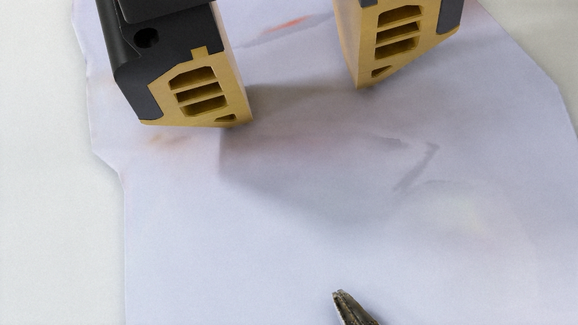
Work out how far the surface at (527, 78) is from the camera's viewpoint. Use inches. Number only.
19.3
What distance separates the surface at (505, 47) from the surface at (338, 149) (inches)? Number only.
2.1
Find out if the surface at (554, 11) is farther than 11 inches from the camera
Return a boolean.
True
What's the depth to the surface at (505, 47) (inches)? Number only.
19.8
